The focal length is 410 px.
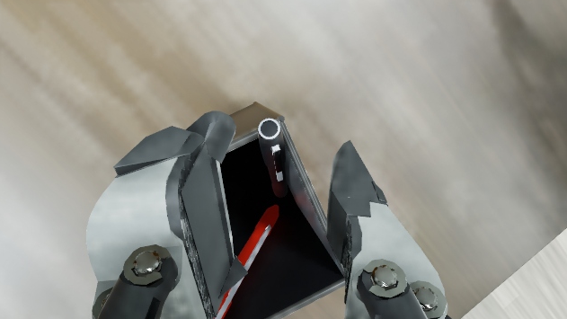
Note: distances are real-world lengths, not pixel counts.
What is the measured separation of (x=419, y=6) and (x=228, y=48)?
0.139m

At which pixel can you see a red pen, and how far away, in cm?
[255,241], 25.1 cm

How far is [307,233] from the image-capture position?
0.250 m

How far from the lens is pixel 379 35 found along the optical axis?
292mm

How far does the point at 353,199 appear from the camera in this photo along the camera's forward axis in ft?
0.356

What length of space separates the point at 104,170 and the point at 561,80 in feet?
1.150

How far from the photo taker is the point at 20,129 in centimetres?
26.6

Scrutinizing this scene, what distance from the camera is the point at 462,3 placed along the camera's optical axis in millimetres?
297

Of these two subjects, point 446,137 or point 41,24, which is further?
point 446,137

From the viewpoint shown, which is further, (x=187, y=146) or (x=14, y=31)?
(x=14, y=31)

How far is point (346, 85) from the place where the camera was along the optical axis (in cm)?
29.5

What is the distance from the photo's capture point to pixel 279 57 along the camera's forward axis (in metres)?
0.284

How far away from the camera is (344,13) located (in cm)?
28.5

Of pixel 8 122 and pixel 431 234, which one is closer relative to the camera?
pixel 8 122

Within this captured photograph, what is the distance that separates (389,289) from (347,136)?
0.228 meters

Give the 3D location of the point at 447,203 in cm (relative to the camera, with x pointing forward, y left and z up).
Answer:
(32.6, -13.0, -3.5)

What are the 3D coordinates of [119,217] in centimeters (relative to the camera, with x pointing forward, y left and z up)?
(8.4, 3.4, -1.2)

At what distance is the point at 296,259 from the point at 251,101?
117mm
